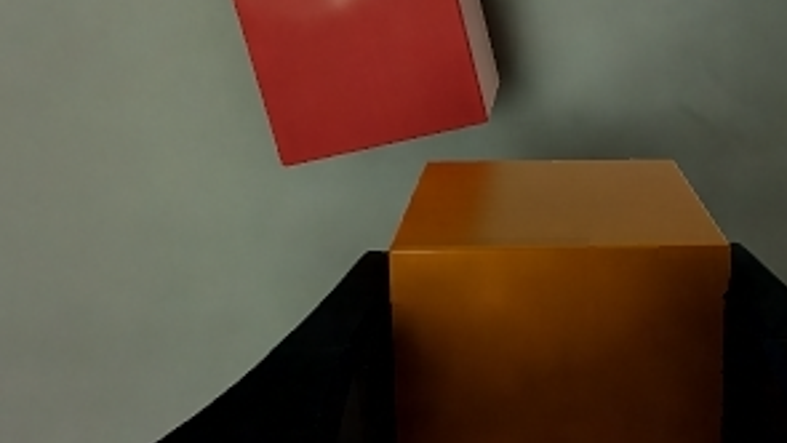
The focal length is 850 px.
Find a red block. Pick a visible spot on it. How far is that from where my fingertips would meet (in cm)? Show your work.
Where the fingertips would meet: pixel (553, 290), depth ≈ 12.3 cm
Red block: pixel (412, 33), depth ≈ 15.2 cm
Forward = object depth − fingertip depth = 15.2 − 12.3 = 2.9 cm
Right of the fingertips ≈ -2.3 cm
Down from the fingertips ≈ -4.0 cm
Total distance = √(forward² + right² + down²) = √(2.9² + (-2.3)² + (-4.0)²) = 5.4 cm
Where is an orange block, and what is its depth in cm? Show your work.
Position in the image: (540, 334)
Edge pixels: (392, 353), (722, 353)
Size in the image = 722 − 392 = 330 px
Physical size ≈ 3.9 cm
Distance from the camera = focal length × physical size / size in the image = 850 × 3.9 / 330 = 10.0 cm
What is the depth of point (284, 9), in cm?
15.2
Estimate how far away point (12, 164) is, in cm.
20.5
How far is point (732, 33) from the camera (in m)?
0.19
